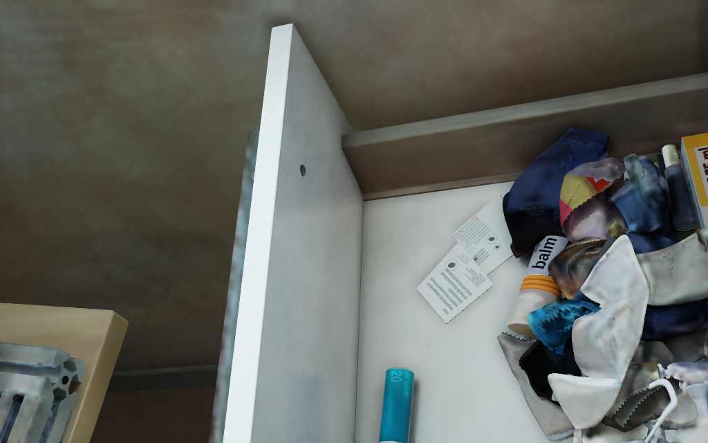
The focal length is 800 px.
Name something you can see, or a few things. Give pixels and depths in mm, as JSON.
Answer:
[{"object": "dark cloth", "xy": [537, 223], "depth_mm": 668}, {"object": "white printed packet", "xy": [448, 296], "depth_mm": 681}]

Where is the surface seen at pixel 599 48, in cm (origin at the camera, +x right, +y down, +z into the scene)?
(20.1, -14.2, 66.0)

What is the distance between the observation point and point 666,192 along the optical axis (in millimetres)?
616

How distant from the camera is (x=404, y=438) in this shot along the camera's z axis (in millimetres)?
618

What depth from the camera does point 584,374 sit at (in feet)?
1.896

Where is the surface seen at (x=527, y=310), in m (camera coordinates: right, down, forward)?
(0.134, 0.069, 0.621)

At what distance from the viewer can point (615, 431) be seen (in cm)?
57.3

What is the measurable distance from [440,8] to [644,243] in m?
0.240

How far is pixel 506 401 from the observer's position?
626mm

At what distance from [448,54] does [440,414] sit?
296mm

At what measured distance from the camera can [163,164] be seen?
0.840 meters

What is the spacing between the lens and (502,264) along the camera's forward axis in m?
0.684

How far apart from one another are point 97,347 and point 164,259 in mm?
399

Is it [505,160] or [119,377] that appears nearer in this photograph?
[505,160]

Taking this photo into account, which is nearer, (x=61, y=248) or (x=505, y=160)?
(x=505, y=160)

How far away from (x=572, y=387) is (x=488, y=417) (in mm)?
88

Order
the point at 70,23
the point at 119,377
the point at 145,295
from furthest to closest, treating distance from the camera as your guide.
the point at 119,377
the point at 145,295
the point at 70,23

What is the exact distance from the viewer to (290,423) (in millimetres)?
532
